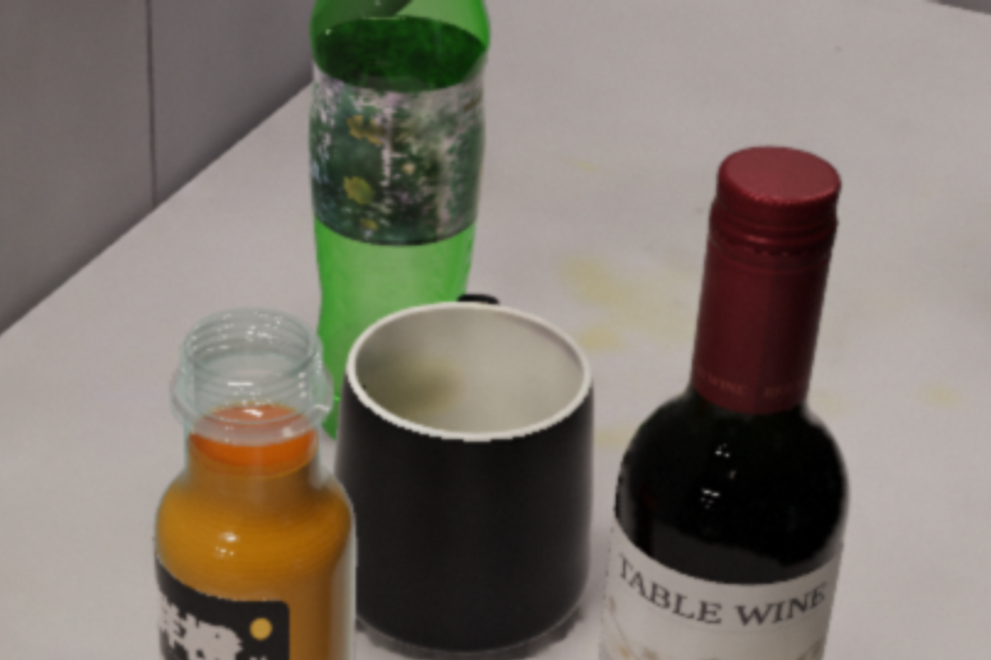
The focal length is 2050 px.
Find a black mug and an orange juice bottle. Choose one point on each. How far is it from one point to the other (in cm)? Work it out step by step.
Black mug: pixel (415, 467), depth: about 65.3 cm
Orange juice bottle: pixel (248, 462), depth: about 51.2 cm
Offset in the image plane: about 3.9 cm
Depth offset = 65.3 - 51.2 = 14.1 cm
Straight-line distance = sqrt(offset in the image plane^2 + depth offset^2) = sqrt(3.9^2 + 14.1^2) = 14.6 cm
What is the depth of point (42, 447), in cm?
78.6
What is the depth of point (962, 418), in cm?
82.7
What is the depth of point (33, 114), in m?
0.829
